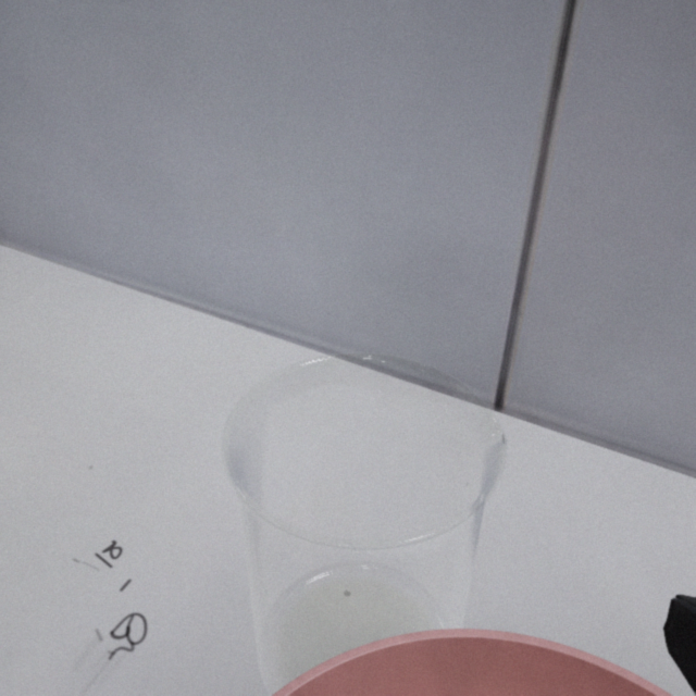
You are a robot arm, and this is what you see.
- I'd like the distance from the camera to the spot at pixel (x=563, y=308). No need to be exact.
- 33 centimetres.
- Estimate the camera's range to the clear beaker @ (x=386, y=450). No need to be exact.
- 25 centimetres.
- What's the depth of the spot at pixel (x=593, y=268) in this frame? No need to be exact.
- 31 centimetres.
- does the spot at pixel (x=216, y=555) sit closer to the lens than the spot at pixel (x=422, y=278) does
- Yes.
